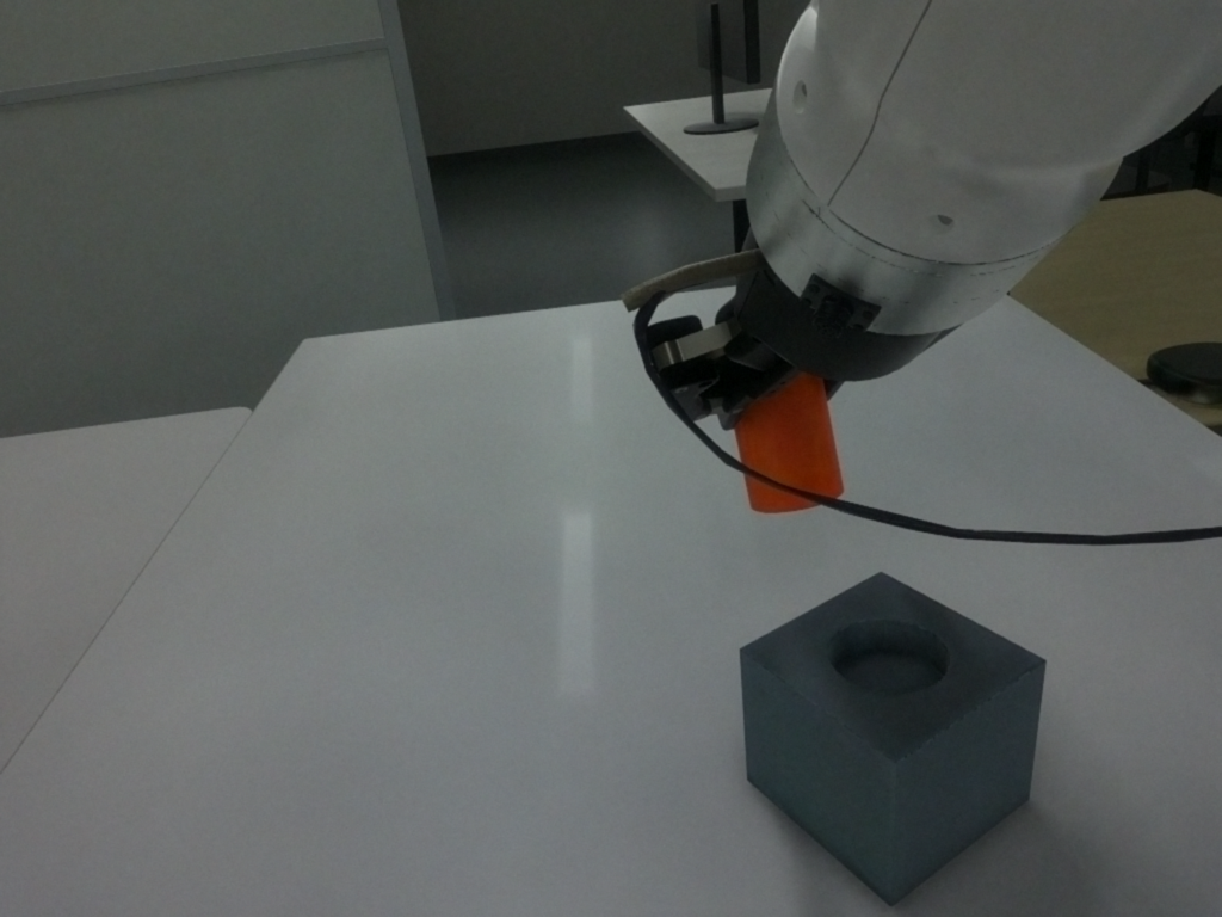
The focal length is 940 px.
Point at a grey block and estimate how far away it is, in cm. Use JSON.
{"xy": [915, 750], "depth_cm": 35.3}
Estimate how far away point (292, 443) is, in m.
0.870
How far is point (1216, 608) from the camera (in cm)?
52.6
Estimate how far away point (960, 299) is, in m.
0.250
